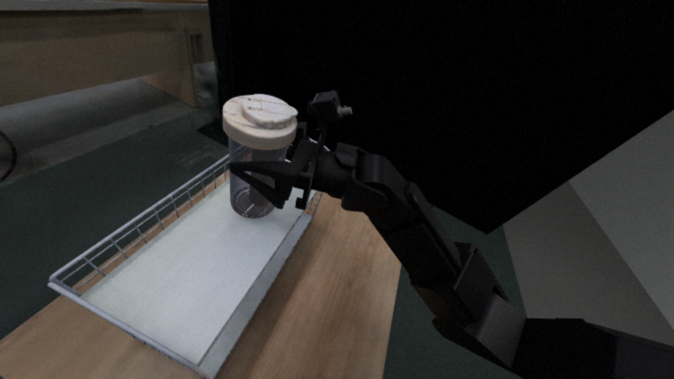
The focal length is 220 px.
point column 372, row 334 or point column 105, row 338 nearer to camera point column 105, row 338
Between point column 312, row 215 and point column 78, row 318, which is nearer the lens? point column 78, row 318
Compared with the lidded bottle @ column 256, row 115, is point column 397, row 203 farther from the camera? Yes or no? yes
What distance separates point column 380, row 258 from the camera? around 64.0 cm
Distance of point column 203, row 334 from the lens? around 25.1 cm
